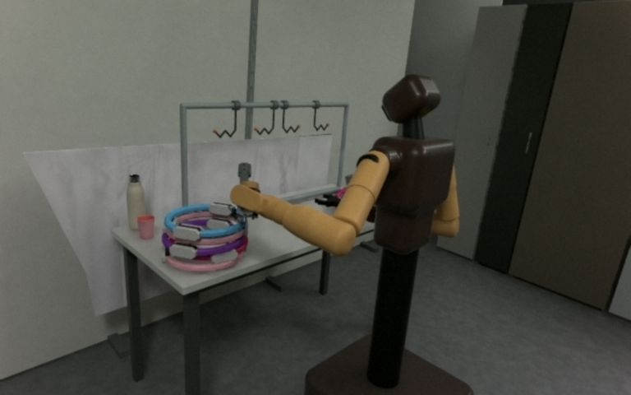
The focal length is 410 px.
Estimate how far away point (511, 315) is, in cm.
260.5
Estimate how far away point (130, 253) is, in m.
1.655
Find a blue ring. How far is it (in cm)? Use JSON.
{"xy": [199, 231], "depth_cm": 130.9}
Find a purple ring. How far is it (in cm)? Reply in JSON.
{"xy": [177, 247], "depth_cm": 131.9}
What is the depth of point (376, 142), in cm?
133.0
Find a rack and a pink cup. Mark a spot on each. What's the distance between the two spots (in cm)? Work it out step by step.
Rack: at (276, 105), depth ~ 182.8 cm
Pink cup: at (145, 228), depth ~ 155.9 cm
Difference in the image plane ~ 70.6 cm
Depth difference = 182.8 - 155.9 = 26.9 cm
Straight-line distance = sqrt(difference in the image plane**2 + depth difference**2) = sqrt(70.6**2 + 26.9**2) = 75.6 cm
